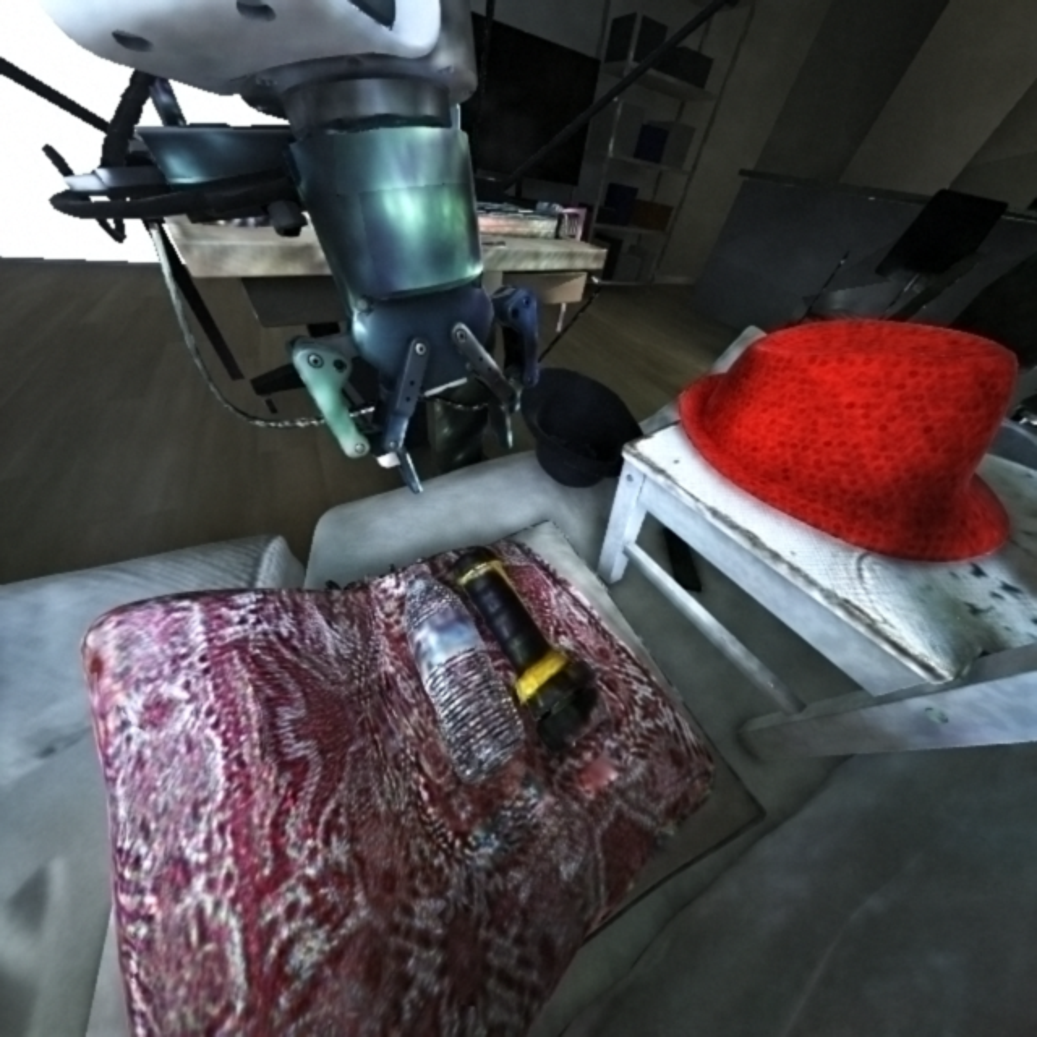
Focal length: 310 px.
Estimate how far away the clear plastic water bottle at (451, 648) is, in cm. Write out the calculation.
Real span ≈ 17.9 cm
Opposite edges: (423, 573), (497, 769)
Apparent span = √((497 − 423)² + (769 − 573)²) = 210 px
Distance from the camera = focal length × real span ÷ apparent span = 310 × 17.9 ÷ 210 = 26.4 cm
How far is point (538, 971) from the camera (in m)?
0.204
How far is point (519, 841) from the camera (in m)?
0.232
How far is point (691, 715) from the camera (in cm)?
31.8
